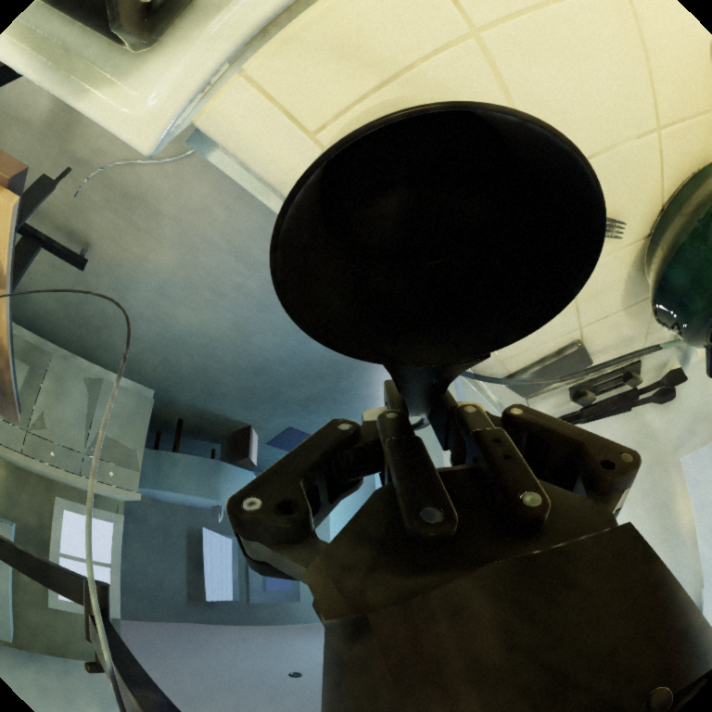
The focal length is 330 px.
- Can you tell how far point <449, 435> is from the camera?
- 13.3 centimetres.
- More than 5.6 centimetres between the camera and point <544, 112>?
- Yes.
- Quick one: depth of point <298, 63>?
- 12.1 centimetres.
